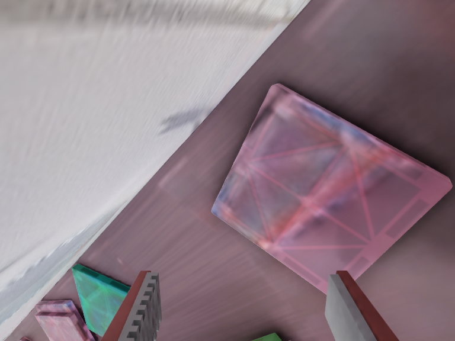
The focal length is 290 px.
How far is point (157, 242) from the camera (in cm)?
19.6
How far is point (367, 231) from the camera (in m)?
0.120
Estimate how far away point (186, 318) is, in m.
0.211
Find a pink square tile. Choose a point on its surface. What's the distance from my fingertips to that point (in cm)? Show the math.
Where the fingertips would meet: pixel (243, 294), depth ≈ 10.7 cm
Pink square tile: pixel (304, 187), depth ≈ 12.6 cm
Forward = object depth - fingertip depth = 12.6 - 10.7 = 1.9 cm
Right of the fingertips ≈ 2.7 cm
Down from the fingertips ≈ -3.8 cm
Distance = sqrt(forward^2 + right^2 + down^2) = sqrt(1.9^2 + 2.7^2 + (-3.8)^2) = 5.0 cm
